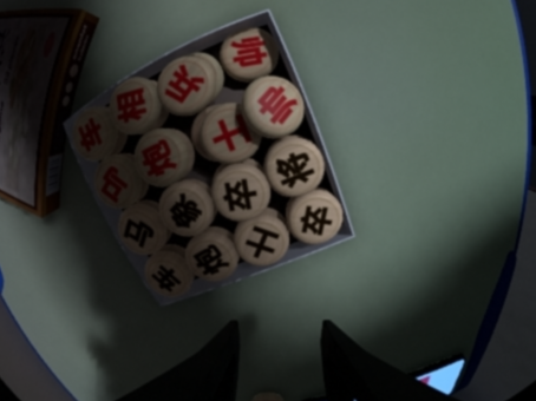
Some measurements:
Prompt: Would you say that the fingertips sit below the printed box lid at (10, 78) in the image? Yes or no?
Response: Yes.

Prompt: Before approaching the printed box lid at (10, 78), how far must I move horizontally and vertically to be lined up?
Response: 15.2 centimeters to the left / 12.9 centimeters up.

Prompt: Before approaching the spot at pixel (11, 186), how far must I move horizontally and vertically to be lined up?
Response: 16.1 centimeters to the left / 6.5 centimeters up.

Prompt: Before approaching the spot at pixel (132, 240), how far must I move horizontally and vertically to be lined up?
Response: 7.3 centimeters to the left / 3.1 centimeters up.

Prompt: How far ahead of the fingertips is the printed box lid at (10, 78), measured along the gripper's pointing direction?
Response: 2.0 centimeters.

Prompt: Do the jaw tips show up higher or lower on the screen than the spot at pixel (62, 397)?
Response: Higher.

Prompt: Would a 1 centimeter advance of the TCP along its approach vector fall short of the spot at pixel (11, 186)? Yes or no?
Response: Yes.

